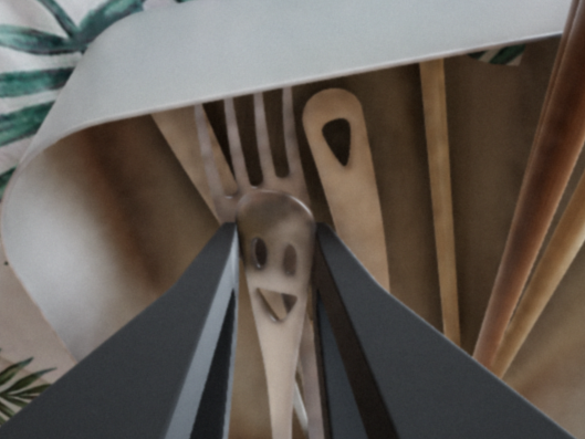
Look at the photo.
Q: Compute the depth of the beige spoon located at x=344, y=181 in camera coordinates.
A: Approximately 135mm.
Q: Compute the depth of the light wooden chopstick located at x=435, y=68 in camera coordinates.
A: Approximately 126mm.
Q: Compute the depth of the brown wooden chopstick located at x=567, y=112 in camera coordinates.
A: Approximately 68mm.
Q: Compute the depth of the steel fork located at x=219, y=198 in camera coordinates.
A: Approximately 140mm.
